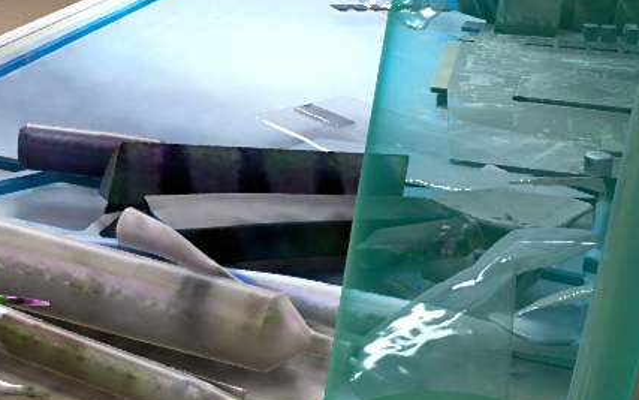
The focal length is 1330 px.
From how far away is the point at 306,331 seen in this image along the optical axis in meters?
0.28

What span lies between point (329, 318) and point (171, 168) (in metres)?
0.07

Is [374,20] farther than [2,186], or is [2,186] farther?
[374,20]

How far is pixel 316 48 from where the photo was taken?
0.55 metres

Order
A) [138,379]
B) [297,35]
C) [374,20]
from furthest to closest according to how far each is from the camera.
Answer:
[374,20] → [297,35] → [138,379]

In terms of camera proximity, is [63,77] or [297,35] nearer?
[63,77]

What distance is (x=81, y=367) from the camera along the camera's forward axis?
268mm

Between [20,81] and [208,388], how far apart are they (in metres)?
0.23

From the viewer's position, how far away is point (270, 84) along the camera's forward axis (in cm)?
49.2

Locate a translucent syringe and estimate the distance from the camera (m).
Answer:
(101,289), 0.287 m

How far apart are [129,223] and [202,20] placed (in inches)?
10.89

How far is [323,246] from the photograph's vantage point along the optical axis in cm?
33.2

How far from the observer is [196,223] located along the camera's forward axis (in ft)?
1.06

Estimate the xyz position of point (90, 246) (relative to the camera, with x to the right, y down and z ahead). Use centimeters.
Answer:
(-5.1, 1.0, 29.4)

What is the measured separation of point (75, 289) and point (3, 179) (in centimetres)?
8.6

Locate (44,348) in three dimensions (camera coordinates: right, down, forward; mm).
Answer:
(-57, 30, 272)

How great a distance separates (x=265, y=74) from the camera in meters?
0.51

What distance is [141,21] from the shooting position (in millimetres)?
560
